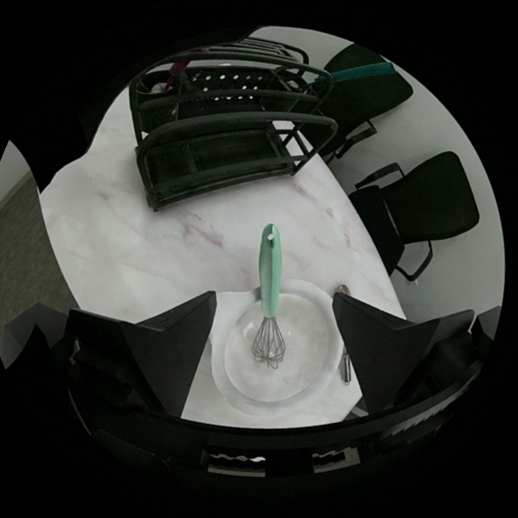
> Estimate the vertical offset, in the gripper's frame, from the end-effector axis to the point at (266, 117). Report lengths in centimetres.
16.8 cm up
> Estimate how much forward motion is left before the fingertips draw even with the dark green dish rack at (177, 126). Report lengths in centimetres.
Approximately 8.4 cm
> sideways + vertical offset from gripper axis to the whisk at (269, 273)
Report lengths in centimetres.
0.2 cm to the left and 1.6 cm down
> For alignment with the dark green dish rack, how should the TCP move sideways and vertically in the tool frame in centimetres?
9.7 cm to the left and 14.2 cm up
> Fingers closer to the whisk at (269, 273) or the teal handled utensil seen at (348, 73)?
The whisk
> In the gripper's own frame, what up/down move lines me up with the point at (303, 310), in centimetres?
13.2 cm down
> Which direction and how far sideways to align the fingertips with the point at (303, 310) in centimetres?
6.5 cm to the right
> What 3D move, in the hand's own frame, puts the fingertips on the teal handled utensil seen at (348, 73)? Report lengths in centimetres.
14.3 cm to the right, 31.1 cm up and 19.1 cm forward
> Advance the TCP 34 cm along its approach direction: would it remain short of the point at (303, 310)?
No
